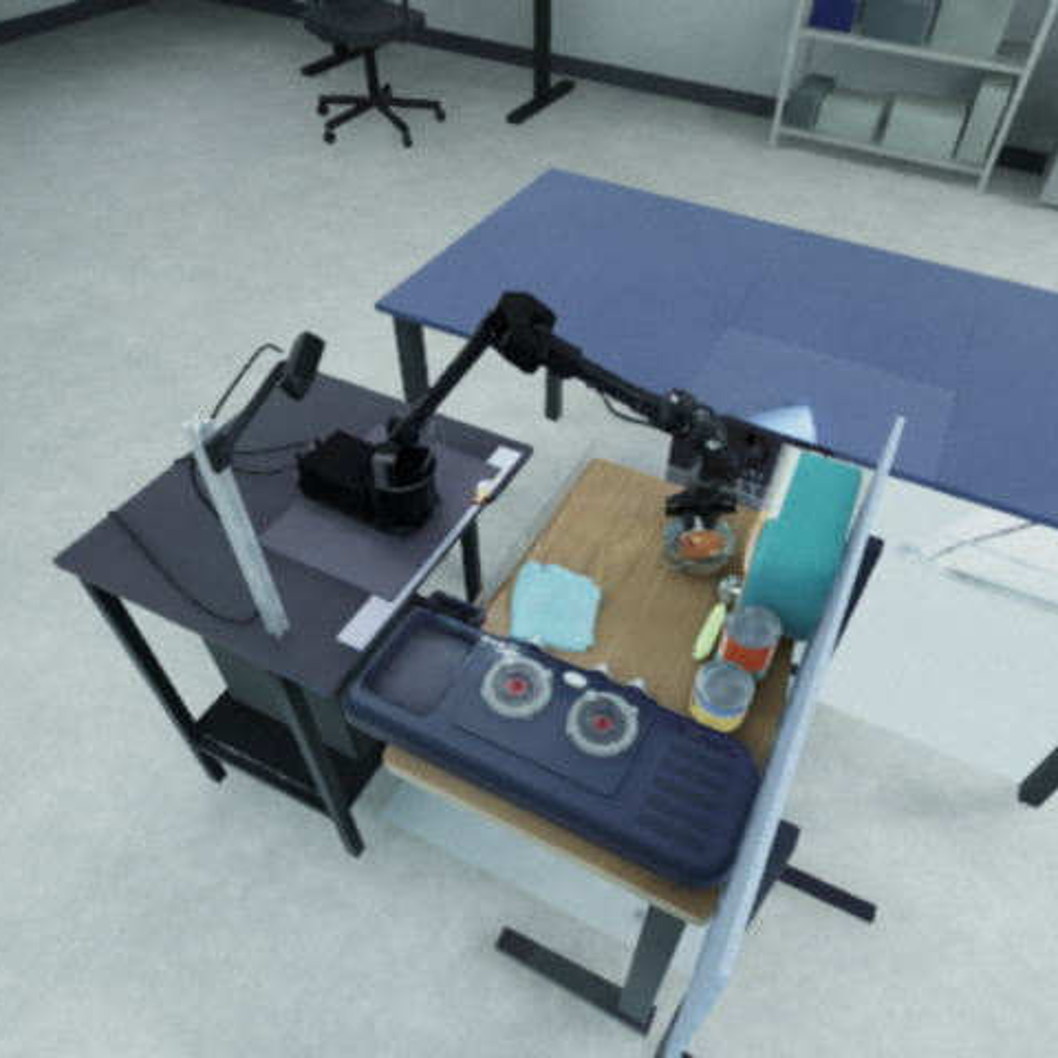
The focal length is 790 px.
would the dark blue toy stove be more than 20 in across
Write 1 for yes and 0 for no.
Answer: 0
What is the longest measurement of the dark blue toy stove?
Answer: 18.8 in
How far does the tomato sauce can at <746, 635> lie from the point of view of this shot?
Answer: 37.8 in
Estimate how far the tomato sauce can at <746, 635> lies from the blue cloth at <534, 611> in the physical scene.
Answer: 11.0 in
